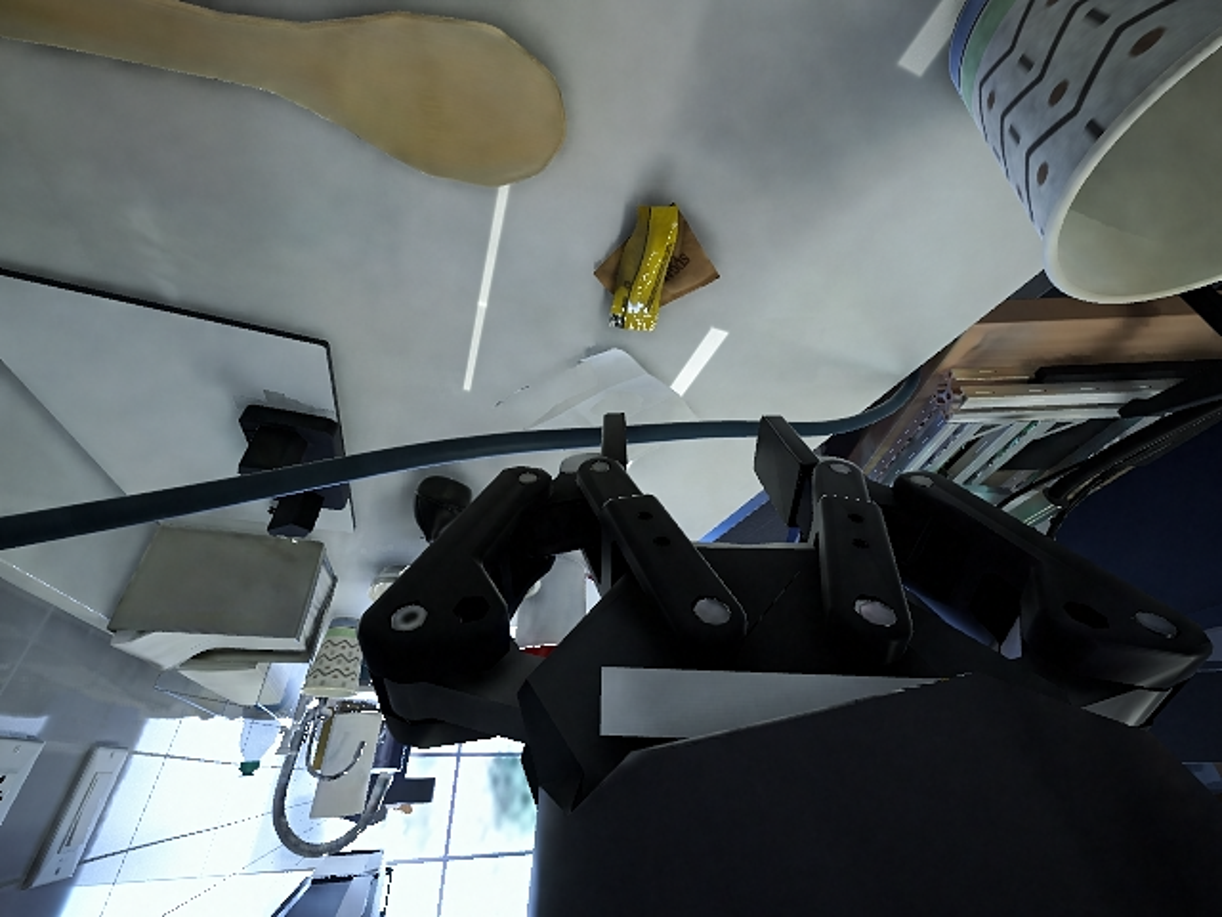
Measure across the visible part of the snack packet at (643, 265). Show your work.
Actual size ~ 2.6 cm
Opposite edges: (621, 260), (666, 270)
Size in pixels = sqrt((666 - 621)**2 + (270 - 260)**2) = 46 px
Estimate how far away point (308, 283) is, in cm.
27.8
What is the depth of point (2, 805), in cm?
40.2
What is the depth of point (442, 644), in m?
0.076
